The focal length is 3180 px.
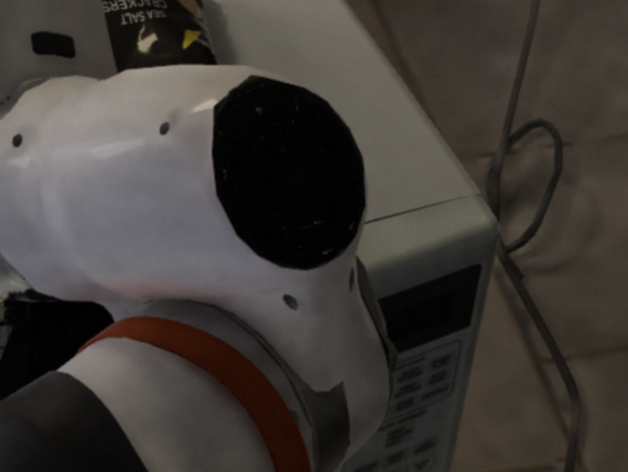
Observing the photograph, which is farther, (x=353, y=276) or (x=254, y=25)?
(x=254, y=25)

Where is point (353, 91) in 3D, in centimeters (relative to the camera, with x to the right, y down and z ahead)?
(2.0, -7.5, 165.1)

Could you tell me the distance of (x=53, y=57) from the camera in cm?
125.1

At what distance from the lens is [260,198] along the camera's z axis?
3.709 ft

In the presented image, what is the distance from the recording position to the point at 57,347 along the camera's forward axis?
4.211 ft

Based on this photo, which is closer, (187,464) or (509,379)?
(187,464)

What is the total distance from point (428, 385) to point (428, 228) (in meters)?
0.106

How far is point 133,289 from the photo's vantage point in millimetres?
1184

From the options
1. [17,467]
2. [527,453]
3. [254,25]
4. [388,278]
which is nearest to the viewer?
[17,467]

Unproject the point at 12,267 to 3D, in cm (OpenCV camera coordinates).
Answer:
(-11.5, 1.2, 121.6)

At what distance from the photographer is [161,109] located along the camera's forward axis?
1.148 meters

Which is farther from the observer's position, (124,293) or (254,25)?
(254,25)

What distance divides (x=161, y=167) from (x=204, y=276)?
0.044 meters

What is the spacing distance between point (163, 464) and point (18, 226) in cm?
12.2

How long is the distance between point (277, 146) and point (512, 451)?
2.056 meters

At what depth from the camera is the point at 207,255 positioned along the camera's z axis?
3.737 ft

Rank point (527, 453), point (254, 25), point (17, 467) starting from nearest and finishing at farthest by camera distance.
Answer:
1. point (17, 467)
2. point (254, 25)
3. point (527, 453)

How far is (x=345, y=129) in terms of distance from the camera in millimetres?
1165

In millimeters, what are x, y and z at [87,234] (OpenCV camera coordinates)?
(-83, 0, 1170)

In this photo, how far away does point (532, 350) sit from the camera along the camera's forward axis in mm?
3273

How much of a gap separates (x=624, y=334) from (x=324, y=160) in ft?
7.145

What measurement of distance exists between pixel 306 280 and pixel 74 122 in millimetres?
107

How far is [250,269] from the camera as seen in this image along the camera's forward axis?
113.9 cm
